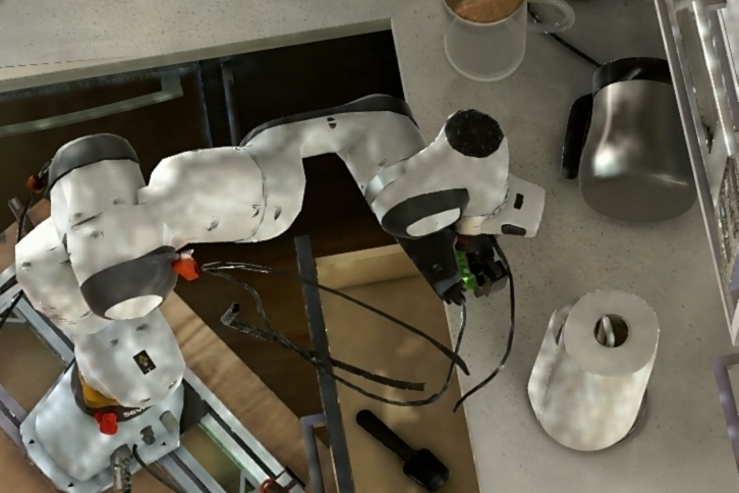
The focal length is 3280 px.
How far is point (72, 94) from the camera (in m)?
4.504
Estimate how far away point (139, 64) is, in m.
4.437
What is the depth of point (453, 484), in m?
4.341
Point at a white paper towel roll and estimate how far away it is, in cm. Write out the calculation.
Pixel: (570, 363)
Endpoints: (539, 350), (646, 385)
Apparent span = √((646 - 539)² + (385 - 350)²) = 113 px
True span ≈ 13.8 cm
Distance = focal length · true span / apparent span = 3280 · 13.8 / 113 = 400.6 cm
